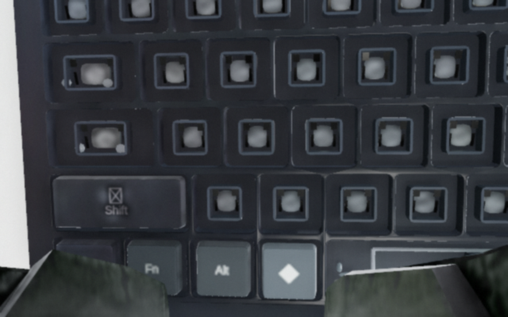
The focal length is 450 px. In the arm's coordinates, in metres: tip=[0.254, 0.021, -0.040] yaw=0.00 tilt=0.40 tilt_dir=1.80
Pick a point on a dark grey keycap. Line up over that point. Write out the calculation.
Dark grey keycap: pixel (213, 270)
Going straight down, the gripper lands at: (258, 233)
Offset right in the picture ≈ -0.013 m
Offset up in the picture ≈ -0.010 m
Picture right, in the arm's axes = (cos(yaw), sin(yaw)) = (cos(0.00), sin(0.00)) = (1.000, 0.000)
Picture up, in the arm's axes = (-sin(yaw), cos(yaw)) = (0.000, 1.000)
Move = offset right × picture right + offset up × picture up = -0.013 × (1.000, 0.000) + (-0.010) × (0.000, 1.000) = (-0.013, -0.010) m
Target = tip + move = (0.254, 0.021) + (-0.013, -0.010) = (0.241, 0.011) m
Distance to move = √((-0.013)² + (-0.010)²) = 0.016 m
Lined up already (within 0.02 m)? 0.016 < 0.02, so yes
